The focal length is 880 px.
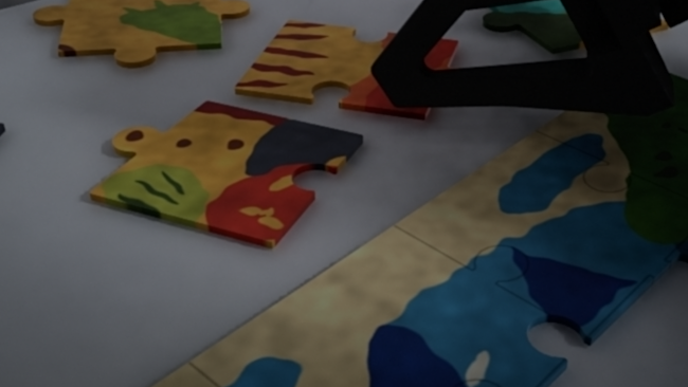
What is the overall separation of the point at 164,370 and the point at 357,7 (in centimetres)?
18.4

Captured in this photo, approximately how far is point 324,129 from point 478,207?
5.6cm

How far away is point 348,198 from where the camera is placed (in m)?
0.233

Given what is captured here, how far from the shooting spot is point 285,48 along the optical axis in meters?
0.297

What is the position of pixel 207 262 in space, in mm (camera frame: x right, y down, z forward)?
(-32, 16, 213)

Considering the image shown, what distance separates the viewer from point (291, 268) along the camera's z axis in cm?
21.1

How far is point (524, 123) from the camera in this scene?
0.262m

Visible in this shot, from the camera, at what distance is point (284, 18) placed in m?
0.323

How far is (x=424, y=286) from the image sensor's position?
200 millimetres

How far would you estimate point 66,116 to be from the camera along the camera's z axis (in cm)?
26.8

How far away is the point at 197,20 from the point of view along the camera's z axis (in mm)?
315

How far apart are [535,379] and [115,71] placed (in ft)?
0.581

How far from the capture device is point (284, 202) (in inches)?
8.93

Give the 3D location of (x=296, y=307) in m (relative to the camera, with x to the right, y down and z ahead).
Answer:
(-0.010, 0.025, 0.196)

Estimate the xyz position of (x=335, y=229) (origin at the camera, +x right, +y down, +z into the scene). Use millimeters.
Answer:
(-2, 9, 222)

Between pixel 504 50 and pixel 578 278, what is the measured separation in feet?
0.400
